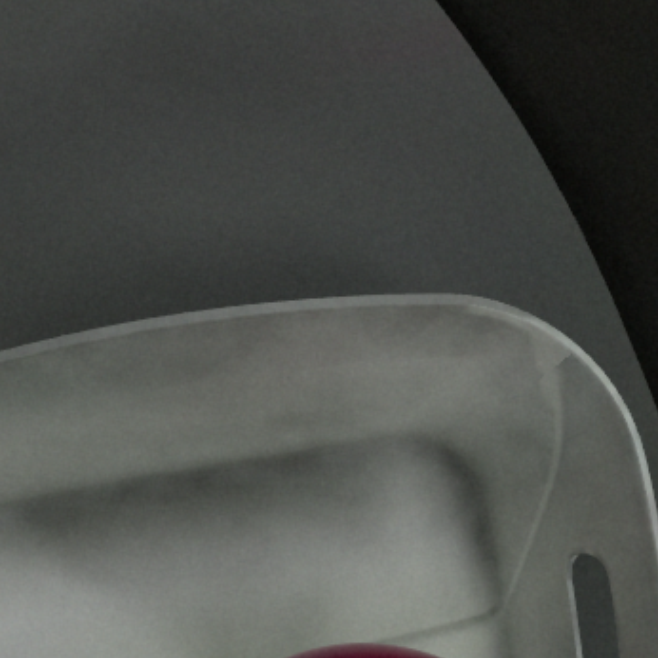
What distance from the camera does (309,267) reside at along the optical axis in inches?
9.06

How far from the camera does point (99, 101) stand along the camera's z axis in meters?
0.265

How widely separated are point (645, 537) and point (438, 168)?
0.213 m

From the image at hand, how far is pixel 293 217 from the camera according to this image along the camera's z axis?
24.1cm

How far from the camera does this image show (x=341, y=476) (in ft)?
0.626

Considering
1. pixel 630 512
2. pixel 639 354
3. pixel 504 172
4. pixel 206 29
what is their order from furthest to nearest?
pixel 639 354
pixel 206 29
pixel 504 172
pixel 630 512

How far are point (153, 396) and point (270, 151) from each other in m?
0.167

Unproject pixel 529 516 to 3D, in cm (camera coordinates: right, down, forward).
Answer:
(6.9, 6.2, 15.8)

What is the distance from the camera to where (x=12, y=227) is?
226 mm

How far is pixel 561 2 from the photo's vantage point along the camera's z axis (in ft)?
1.475

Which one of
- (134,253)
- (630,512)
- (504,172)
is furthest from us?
(504,172)

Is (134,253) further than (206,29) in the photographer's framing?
No

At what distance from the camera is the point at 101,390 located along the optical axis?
124 mm

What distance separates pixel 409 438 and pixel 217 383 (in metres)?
0.092

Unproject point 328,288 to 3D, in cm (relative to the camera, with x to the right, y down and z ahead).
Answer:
(-0.1, -1.8, 22.7)

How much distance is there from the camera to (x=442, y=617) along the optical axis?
172 millimetres

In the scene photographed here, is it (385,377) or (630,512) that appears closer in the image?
(630,512)

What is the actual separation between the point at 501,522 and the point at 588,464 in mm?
59

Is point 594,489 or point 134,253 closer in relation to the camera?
point 594,489

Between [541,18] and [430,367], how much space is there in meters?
0.546

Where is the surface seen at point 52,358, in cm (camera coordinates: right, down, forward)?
(-6.3, 0.3, 10.7)

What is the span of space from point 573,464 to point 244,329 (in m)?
0.100

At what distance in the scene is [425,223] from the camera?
249 mm
